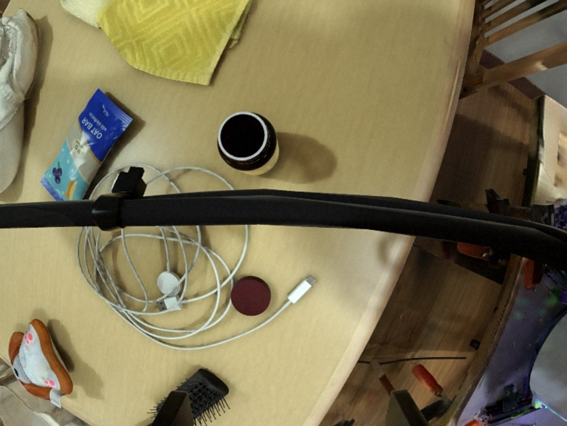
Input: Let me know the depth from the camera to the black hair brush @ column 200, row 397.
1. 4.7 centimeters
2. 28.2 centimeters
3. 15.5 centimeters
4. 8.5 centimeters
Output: 2. 28.2 centimeters
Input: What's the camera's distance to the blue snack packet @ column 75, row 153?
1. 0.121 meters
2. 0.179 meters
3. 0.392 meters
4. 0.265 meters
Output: 4. 0.265 meters
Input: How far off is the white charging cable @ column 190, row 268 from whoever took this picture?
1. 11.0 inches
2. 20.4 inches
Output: 1. 11.0 inches
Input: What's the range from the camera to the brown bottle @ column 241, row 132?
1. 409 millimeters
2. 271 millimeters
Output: 2. 271 millimeters
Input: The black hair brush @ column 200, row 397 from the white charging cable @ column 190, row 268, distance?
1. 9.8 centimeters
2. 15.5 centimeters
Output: 2. 15.5 centimeters
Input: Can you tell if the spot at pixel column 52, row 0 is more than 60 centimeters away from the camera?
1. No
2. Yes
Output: 1. No
